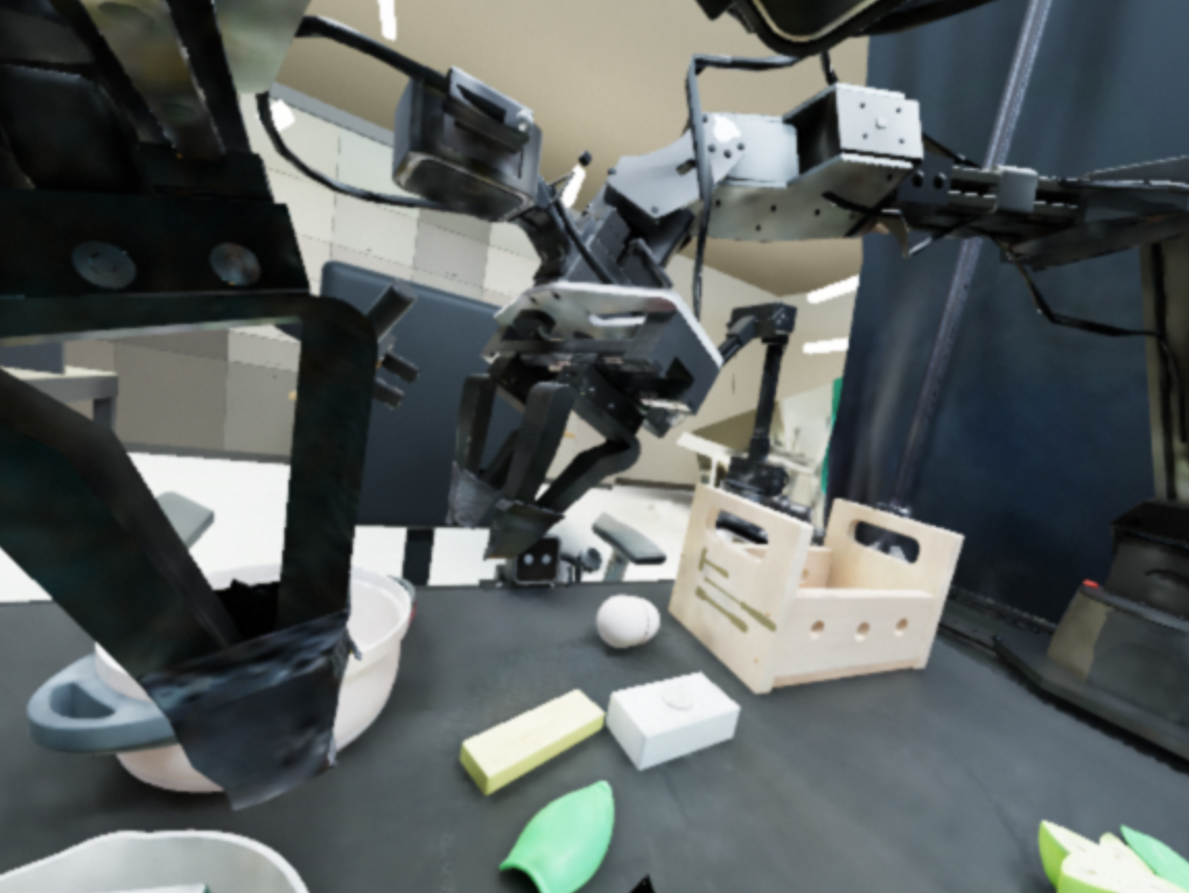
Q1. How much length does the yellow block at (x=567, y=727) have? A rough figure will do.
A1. Estimated 8 cm.

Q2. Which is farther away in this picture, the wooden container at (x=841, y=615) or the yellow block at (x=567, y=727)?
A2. I'd go with the wooden container.

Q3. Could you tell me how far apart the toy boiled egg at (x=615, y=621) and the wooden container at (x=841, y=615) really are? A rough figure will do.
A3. Roughly 17 cm.

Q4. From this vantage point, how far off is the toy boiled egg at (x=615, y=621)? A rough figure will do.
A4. The depth is 33 cm.

